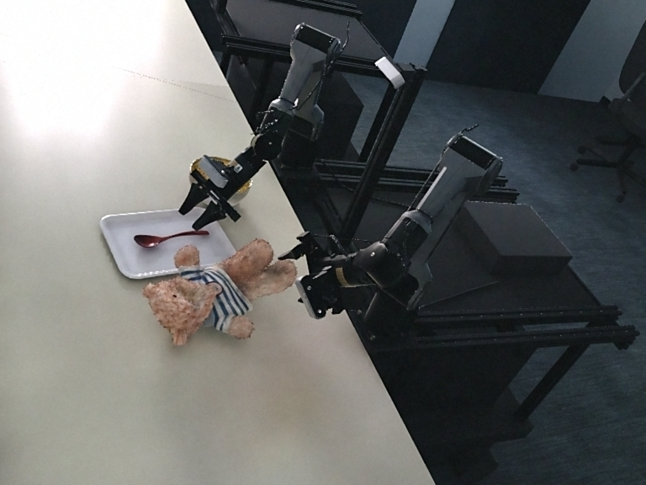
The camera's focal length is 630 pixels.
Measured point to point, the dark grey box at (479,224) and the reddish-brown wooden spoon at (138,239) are ninety centimetres apart.
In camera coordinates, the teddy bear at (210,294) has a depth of one hundred sixteen centimetres.
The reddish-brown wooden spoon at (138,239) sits one hundred thirty-four centimetres from the camera.
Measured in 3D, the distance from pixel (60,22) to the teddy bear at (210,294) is one hundred thirty centimetres.
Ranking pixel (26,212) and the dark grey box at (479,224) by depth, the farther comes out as the dark grey box at (479,224).
